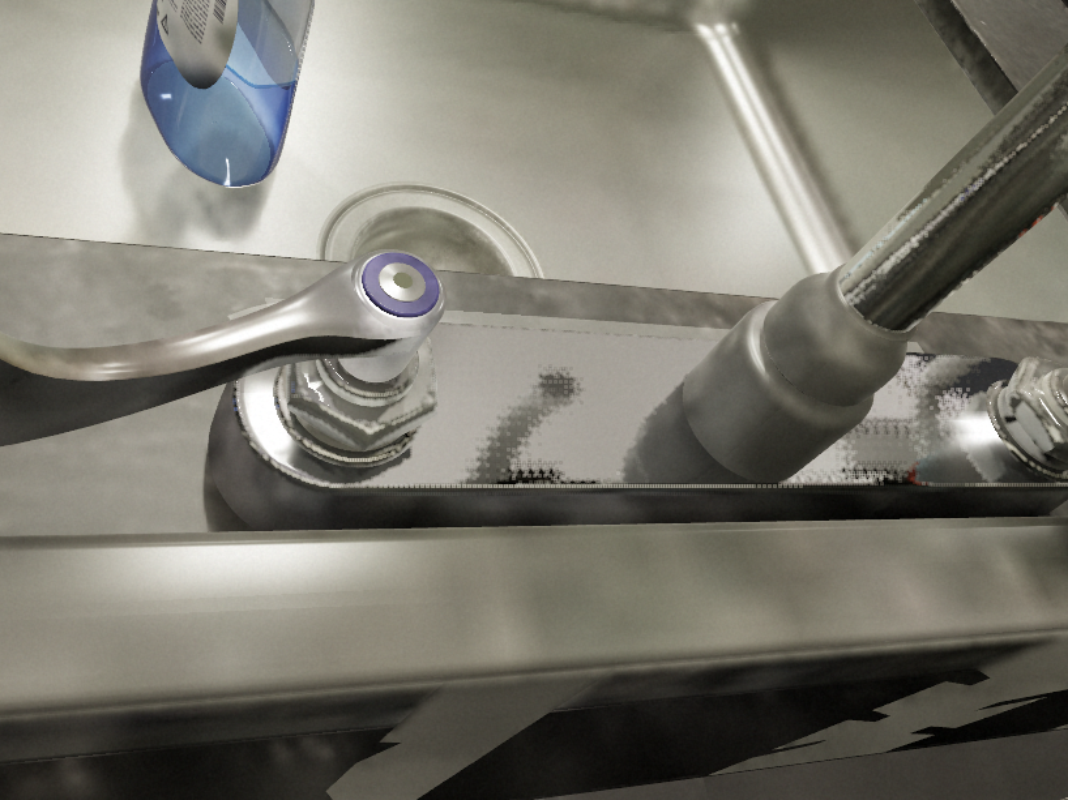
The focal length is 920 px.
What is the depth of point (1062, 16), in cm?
54.0
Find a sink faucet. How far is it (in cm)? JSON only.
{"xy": [975, 209], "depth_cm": 16.5}
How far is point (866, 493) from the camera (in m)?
0.235
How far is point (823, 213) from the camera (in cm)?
57.0
